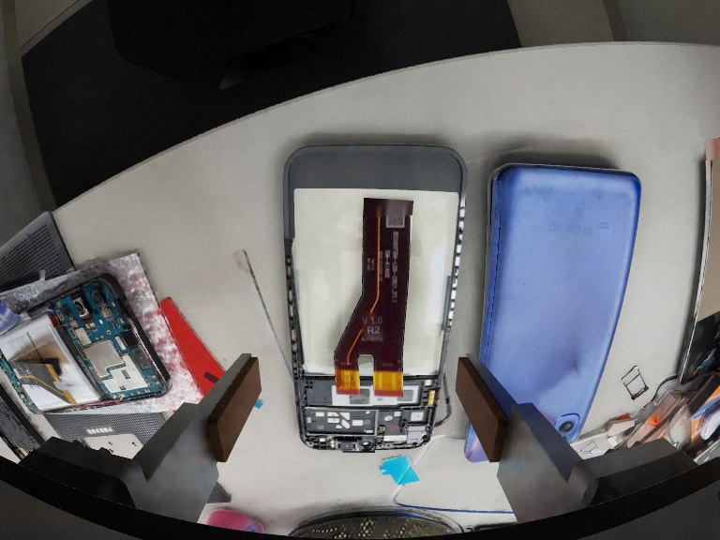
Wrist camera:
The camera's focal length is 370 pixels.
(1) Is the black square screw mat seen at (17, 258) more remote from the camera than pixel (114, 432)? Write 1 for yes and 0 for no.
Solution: 0
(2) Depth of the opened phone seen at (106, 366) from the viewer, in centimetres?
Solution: 16.8 centimetres
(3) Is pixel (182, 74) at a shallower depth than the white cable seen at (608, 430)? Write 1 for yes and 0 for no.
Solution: 0
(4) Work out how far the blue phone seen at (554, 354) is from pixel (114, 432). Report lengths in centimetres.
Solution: 27.9 centimetres
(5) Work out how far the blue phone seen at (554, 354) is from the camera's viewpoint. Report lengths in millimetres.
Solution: 157 millimetres
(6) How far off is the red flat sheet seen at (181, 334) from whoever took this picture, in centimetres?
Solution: 17.2 centimetres
